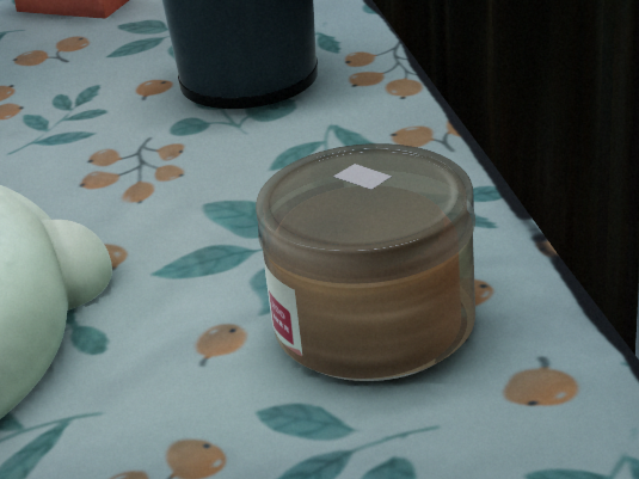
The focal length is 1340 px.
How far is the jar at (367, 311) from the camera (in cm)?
52.9
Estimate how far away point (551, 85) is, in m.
1.237
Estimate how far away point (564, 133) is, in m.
1.257
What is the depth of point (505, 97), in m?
1.276
